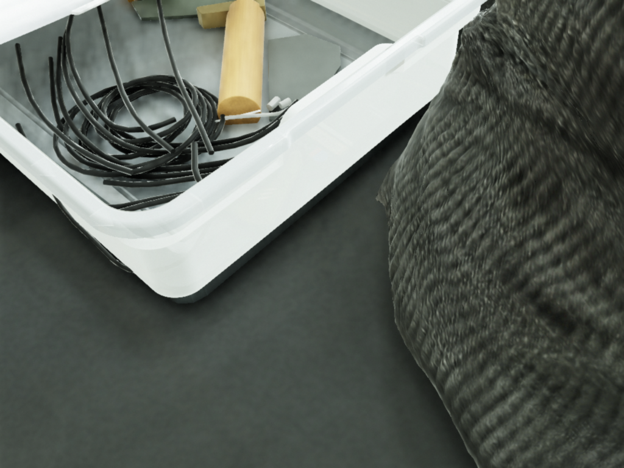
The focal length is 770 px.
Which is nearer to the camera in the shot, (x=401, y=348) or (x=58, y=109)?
(x=401, y=348)

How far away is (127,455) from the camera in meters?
0.516

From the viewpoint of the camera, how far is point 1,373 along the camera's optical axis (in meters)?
0.566

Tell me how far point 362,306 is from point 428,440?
11.5 centimetres

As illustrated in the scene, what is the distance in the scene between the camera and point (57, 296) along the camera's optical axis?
1.988 feet

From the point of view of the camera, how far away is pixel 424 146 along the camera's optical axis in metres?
0.539

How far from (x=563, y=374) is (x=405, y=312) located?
0.383 feet

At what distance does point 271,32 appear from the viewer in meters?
0.772

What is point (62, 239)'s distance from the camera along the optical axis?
64.3 cm

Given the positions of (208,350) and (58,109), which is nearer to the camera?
(208,350)

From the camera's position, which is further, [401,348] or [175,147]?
[175,147]

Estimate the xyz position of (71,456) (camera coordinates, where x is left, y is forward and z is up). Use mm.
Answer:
(163, 520, -150)

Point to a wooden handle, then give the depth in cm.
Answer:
[239, 47], 70.9 cm

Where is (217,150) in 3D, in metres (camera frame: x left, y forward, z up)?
(0.078, 0.632, 0.069)

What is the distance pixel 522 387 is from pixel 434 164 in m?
0.164

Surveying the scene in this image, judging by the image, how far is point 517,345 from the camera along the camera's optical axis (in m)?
0.441

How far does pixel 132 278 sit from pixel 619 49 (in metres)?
0.392

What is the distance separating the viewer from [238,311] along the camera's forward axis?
581 mm
